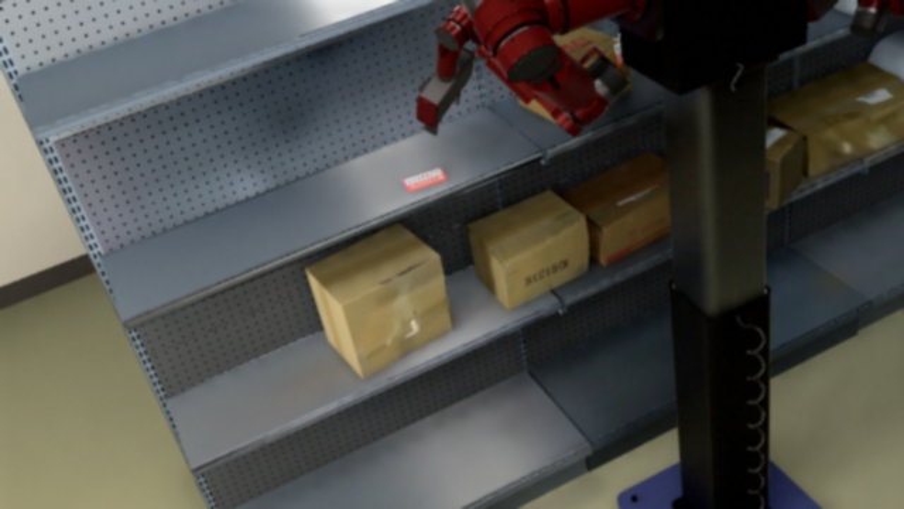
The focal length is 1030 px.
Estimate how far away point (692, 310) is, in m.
2.218
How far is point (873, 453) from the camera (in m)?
2.789
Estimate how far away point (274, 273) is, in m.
2.493
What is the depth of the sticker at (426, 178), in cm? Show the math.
Physical span ≈ 8.9 cm
Opposite edges: (405, 186), (443, 173)
Span in pixels = √((443 − 405)² + (186 − 173)²) = 40 px
Distance from the camera = focal length × physical span ÷ span in pixels = 1030 × 8.9 ÷ 40 = 229.2 cm
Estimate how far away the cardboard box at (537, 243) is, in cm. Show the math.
Physical span ≈ 32.4 cm
Opposite edges: (476, 274), (585, 220)
Span in pixels = √((585 − 476)² + (274 − 220)²) = 122 px
Distance from the camera = focal length × physical span ÷ span in pixels = 1030 × 32.4 ÷ 122 = 273.5 cm
